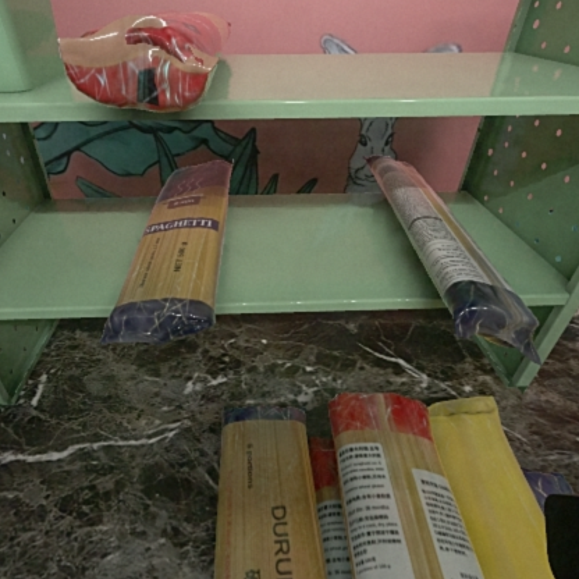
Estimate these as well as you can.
Query: I need the actual distance from the point at <66, 288> to the blue ended pasta bag at pixel <267, 540>, not the on-screen one. No need to be exact.
Result: As the crow flies, the point at <66, 288> to the blue ended pasta bag at pixel <267, 540> is 24 centimetres.
Query: Which is the more faraway one, the point at <2, 82> or the blue ended pasta bag at pixel <267, 540>?
Result: Measured from the camera, the farther of the point at <2, 82> and the blue ended pasta bag at pixel <267, 540> is the blue ended pasta bag at pixel <267, 540>.
Query: distance from camera to the point at <262, 448>? No need to be exact.
Result: From the viewpoint of this photo, the point at <262, 448> is 32 centimetres away.
Query: How far off is the point at <443, 205> from whoever took this picture? No need to be exact.
Result: Looking through the camera, the point at <443, 205> is about 37 centimetres away.
Query: Which one is closer to the lens, the point at <576, 125> or the point at <146, 113>, in this image?
Result: Of the point at <576, 125> and the point at <146, 113>, the one in front from the camera's view is the point at <146, 113>.
Query: depth from camera for the point at <66, 288>
No need to be exact.
Result: The photo places the point at <66, 288> at a depth of 31 centimetres.
